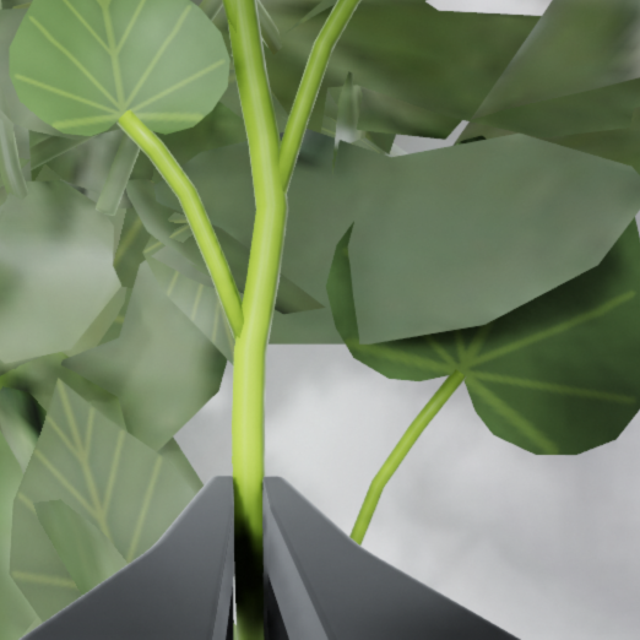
Query: how far do my fingers have to go to hit the green leaf at (x=592, y=336), each way
Report lengths in centimeters. A rough figure will do. Say it as you would aloud.
Result: Eight centimetres to the right, zero centimetres up, six centimetres forward.
